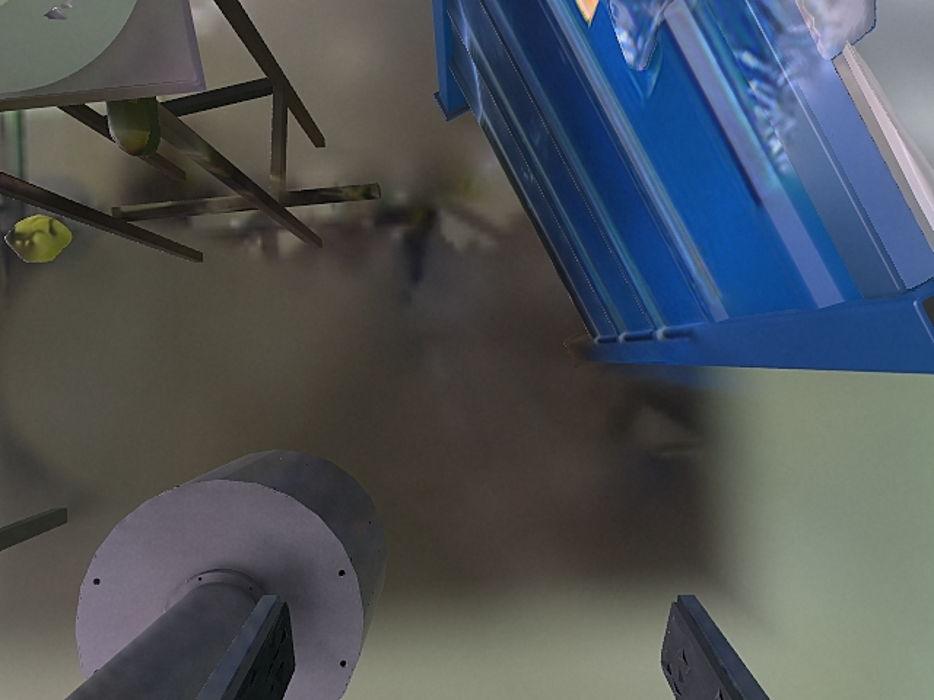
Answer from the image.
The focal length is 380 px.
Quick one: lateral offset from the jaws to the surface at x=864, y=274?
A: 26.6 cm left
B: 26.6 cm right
B: 26.6 cm right
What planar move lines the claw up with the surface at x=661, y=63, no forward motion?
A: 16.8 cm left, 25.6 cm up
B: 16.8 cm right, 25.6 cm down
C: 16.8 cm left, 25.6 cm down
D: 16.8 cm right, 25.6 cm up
D: 16.8 cm right, 25.6 cm up
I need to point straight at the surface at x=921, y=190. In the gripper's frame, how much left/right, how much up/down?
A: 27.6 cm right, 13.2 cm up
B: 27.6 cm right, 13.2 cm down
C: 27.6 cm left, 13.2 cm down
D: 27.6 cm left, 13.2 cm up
A: 27.6 cm right, 13.2 cm up
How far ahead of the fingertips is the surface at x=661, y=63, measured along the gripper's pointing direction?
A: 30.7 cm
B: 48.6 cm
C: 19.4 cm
A: 30.7 cm
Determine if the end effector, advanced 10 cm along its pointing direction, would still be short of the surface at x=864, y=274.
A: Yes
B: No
A: Yes
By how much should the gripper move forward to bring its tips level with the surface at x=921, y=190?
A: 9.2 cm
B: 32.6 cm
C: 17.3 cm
C: 17.3 cm
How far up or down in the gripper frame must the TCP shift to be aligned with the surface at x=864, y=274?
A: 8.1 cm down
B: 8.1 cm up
B: 8.1 cm up
